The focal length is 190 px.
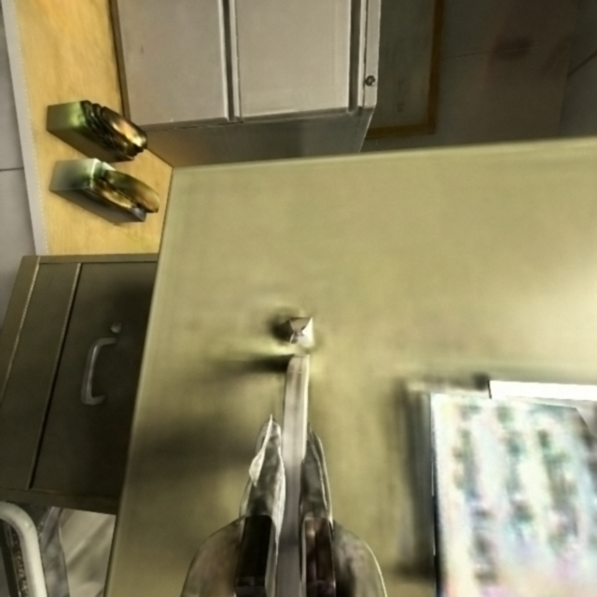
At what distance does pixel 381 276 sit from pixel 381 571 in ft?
0.436

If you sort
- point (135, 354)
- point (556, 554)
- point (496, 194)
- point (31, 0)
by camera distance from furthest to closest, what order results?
1. point (31, 0)
2. point (135, 354)
3. point (496, 194)
4. point (556, 554)

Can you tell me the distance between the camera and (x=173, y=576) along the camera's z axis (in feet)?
0.298

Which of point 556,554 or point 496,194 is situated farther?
point 496,194

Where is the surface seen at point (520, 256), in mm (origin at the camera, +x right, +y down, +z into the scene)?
(115, -21, 98)

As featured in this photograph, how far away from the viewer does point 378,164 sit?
0.382 feet

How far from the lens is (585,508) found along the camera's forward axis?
3.04 inches

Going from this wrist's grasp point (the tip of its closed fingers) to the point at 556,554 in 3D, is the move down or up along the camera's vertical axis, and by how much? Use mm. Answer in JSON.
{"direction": "down", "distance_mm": 33}

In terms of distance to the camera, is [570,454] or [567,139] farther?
[567,139]

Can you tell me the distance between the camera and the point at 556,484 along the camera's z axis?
79 mm

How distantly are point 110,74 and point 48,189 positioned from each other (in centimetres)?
38.9

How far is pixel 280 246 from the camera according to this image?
114 mm

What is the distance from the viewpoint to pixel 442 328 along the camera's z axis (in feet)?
0.316

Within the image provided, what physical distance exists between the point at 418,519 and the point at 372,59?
746 mm

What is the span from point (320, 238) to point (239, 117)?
58.9 cm

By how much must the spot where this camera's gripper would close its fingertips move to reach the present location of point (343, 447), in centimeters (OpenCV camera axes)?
(2.5, 0.5, 1.3)

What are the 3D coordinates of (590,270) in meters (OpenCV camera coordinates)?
(0.144, -0.014, 0.094)

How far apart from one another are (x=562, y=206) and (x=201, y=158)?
33.54 inches

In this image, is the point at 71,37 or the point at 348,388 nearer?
the point at 348,388

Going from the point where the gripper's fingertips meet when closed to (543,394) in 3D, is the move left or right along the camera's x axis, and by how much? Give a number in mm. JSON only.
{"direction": "right", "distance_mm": 115}

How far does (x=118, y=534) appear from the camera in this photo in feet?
0.317

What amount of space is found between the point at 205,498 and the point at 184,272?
12.1cm

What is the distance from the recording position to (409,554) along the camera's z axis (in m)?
0.083

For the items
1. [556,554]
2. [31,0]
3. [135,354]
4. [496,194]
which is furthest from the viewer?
[31,0]

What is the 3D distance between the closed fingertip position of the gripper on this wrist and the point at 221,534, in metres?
0.033

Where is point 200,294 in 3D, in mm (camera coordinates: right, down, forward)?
(-59, -3, 115)

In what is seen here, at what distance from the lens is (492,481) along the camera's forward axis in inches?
3.14
